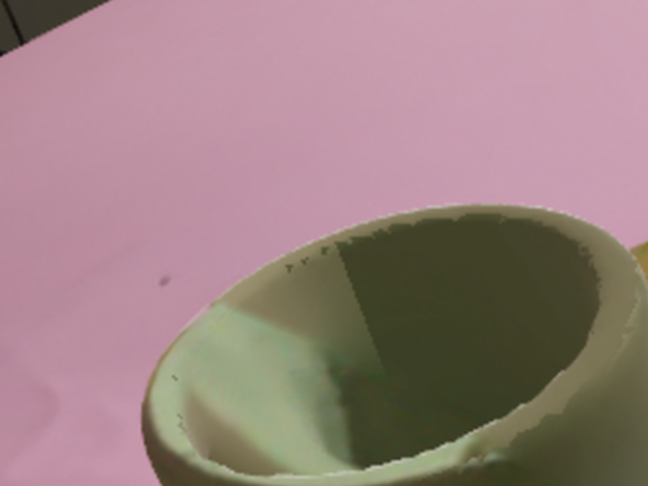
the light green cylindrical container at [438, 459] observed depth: 16.5 cm
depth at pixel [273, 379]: 23.0 cm
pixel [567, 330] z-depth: 22.1 cm
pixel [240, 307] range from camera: 22.3 cm
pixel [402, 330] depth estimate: 23.8 cm
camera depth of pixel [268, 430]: 22.9 cm
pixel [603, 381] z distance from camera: 17.2 cm
